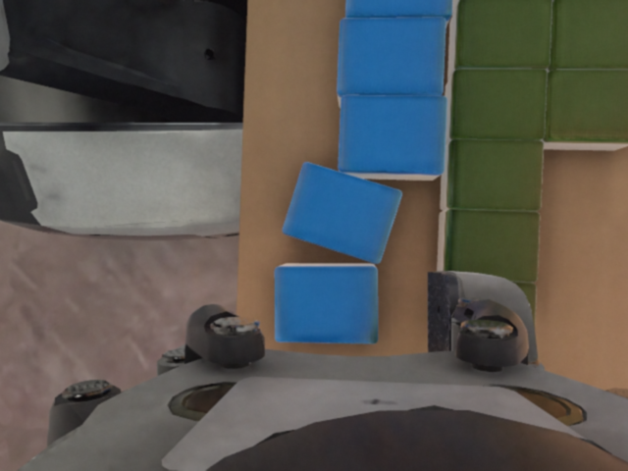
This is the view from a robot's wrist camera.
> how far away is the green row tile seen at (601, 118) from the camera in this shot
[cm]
The green row tile seen at (601, 118) sits about 15.6 centimeters away.
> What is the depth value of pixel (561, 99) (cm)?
Approximately 15.8 centimeters.
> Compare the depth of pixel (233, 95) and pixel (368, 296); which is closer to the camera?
Pixel (368, 296) is nearer the lens.
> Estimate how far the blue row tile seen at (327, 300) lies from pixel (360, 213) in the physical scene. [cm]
Straight line: 3.8 centimeters.
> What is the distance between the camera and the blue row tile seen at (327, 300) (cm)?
It's about 16.5 centimeters away.
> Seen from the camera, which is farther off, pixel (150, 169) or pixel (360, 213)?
I'd go with pixel (150, 169).
